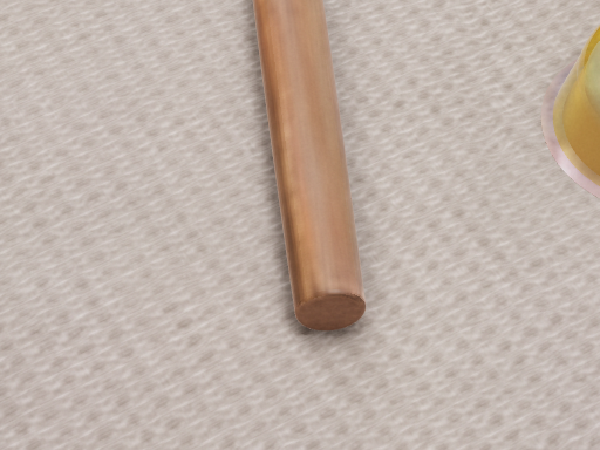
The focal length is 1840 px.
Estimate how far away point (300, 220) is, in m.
0.657
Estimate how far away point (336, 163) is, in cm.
67.2
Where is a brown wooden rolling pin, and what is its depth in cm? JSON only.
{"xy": [325, 239], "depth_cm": 64.9}
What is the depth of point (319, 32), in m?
0.709
